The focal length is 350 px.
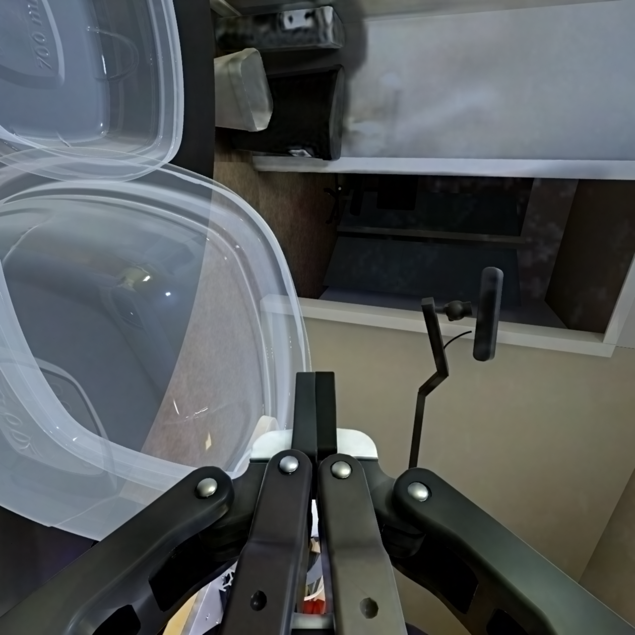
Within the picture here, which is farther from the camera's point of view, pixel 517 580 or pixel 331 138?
pixel 331 138

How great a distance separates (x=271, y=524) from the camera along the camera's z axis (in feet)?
0.255

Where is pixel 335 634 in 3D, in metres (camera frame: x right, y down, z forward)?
(0.003, 0.055, 0.061)

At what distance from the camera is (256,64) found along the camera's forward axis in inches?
59.56

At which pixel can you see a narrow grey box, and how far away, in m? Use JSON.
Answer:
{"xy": [248, 31], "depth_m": 1.583}

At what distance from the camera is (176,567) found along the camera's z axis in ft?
0.296

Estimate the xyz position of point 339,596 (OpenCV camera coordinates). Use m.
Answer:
(0.004, 0.050, 0.063)

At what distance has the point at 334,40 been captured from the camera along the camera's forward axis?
1578 mm

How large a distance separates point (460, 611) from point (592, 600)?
29 mm

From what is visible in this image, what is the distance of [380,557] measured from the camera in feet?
0.227

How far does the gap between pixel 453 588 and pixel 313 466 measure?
1.73 inches

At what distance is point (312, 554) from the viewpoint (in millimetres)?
852

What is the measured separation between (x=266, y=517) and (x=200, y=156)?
41.6cm

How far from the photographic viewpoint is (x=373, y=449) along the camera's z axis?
0.102 metres

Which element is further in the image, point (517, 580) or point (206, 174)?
point (206, 174)

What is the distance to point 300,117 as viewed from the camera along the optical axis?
5.488ft

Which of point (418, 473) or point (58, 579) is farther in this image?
point (418, 473)
